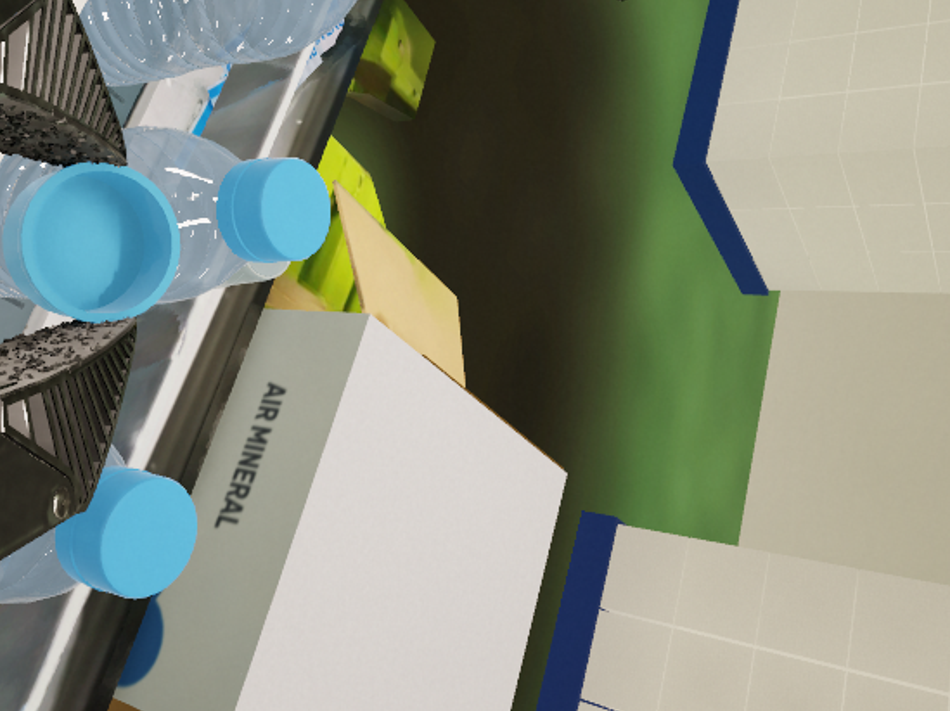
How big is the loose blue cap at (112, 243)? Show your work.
True size ≈ 3.5 cm
Edges: (3, 243), (179, 243)
Size in pixels = 179 − 3 = 176 px
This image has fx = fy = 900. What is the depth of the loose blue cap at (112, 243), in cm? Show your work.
Depth = focal length × true size / size in pixels = 900 × 3.5 / 176 = 17.9 cm
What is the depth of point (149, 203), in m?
0.20
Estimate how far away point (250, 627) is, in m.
0.50
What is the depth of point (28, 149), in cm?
17.2
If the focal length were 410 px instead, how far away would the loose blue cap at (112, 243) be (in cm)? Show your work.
Depth = focal length × true size / size in pixels = 410 × 3.5 / 176 = 8.2 cm
